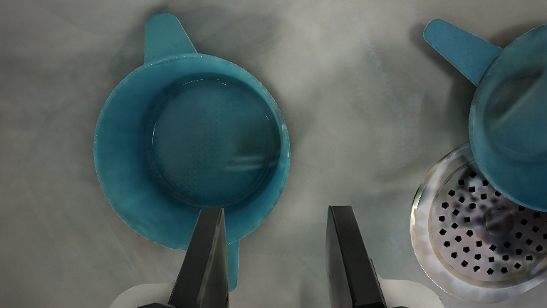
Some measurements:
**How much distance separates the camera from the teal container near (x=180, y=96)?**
216mm

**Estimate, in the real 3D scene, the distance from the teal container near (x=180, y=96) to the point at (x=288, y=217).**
100mm

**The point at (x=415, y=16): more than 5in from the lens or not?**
yep

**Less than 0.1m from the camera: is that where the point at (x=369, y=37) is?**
nope

